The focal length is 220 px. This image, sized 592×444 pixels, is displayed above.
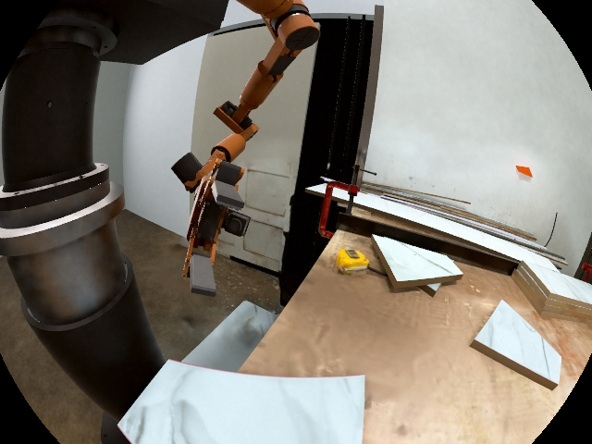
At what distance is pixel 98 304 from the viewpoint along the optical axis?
135 mm

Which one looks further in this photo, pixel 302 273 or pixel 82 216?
pixel 302 273

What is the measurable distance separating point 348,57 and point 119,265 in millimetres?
1734

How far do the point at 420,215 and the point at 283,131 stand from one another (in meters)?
1.102

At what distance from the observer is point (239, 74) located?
1.485m

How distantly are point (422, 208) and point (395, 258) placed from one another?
758 millimetres

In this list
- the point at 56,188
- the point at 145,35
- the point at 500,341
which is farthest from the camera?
the point at 500,341

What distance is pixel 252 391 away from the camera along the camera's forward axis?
0.171m

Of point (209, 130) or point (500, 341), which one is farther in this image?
point (209, 130)

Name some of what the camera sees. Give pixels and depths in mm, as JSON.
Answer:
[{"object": "yellow tape measure", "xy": [351, 260], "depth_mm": 428}, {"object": "tile", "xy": [525, 281], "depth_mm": 382}]

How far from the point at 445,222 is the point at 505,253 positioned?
31.1 cm

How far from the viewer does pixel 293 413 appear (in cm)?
15.4

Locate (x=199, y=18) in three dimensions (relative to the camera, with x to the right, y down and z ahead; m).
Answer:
(-0.083, -0.174, 0.122)

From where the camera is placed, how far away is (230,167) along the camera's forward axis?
0.704 ft

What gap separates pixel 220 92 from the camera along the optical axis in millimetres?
1589

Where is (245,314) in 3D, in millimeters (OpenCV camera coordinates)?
(-291, 536, 1189)

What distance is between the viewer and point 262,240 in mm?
1872

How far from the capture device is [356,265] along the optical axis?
0.420m
